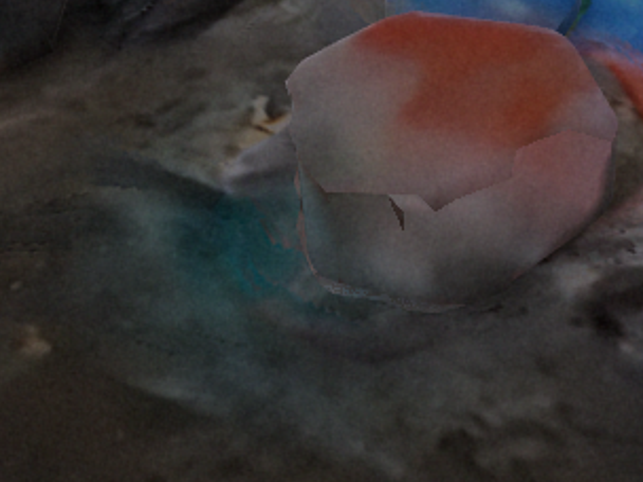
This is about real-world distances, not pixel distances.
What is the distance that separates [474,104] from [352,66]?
0.151 ft

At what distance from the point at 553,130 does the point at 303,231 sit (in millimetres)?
97

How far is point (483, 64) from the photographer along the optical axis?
625 mm

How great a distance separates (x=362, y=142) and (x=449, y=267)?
0.049m

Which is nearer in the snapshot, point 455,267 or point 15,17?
point 455,267

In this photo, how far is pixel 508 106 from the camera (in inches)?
23.92

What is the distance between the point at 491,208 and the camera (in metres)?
0.591

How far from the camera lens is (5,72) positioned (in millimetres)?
717

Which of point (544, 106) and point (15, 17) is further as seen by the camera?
point (15, 17)

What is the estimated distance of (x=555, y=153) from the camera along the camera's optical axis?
1.982 ft

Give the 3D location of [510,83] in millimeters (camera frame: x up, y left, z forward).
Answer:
(53, -63, 617)

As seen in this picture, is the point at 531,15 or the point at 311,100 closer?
the point at 311,100

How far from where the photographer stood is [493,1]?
2.331ft

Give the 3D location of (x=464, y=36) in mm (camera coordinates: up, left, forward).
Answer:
(70, -49, 637)

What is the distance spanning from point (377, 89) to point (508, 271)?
0.074 m

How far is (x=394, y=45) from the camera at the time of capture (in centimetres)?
63.5

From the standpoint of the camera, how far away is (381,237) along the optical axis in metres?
0.601

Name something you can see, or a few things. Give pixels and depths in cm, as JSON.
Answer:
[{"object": "crumpled bag", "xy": [434, 191], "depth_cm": 58.1}]
